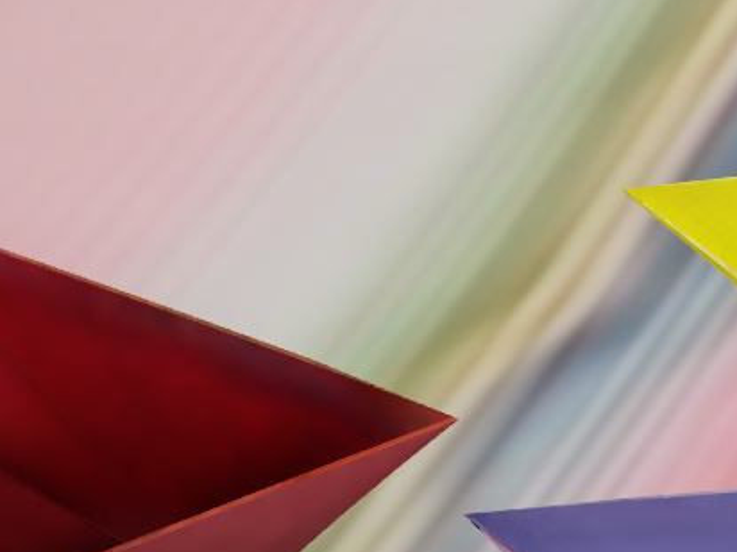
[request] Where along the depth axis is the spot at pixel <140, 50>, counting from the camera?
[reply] It's 0.404m away.
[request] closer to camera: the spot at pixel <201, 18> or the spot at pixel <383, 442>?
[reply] Going with the spot at pixel <383, 442>.
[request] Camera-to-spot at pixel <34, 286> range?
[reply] 0.317m.
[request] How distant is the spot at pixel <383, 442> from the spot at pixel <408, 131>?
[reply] Somewhere around 0.094m.
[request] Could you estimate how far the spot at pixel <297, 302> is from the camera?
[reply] About 0.371m.
